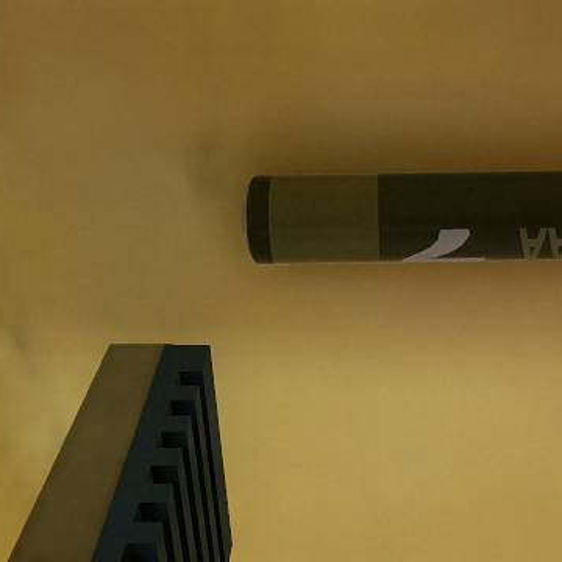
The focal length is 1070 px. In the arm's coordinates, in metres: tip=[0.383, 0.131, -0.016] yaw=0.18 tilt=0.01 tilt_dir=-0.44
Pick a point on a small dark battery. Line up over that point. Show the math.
Small dark battery: pixel (317, 219)
Spot straight below the gripper: (508, 253)
Gap right in the picture ≈ -0.024 m
Gap up in the picture ≈ 0.009 m
Picture right, in the arm's axes = (cos(yaw), sin(yaw)) = (cos(0.18), sin(0.18)) = (0.984, 0.179)
Picture up, in the arm's axes = (-sin(yaw), cos(yaw)) = (-0.179, 0.984)
Move = gap right × picture right + gap up × picture up = -0.024 × (0.984, 0.179) + 0.009 × (-0.179, 0.984) = (-0.025, 0.005) m
Target = tip + move = (0.383, 0.131) + (-0.025, 0.005) = (0.358, 0.136) m
Distance to move = √((-0.025)² + 0.005²) = 0.025 m
Lined up before moving (within 0.02 m)? 0.025 ≥ 0.02, so no
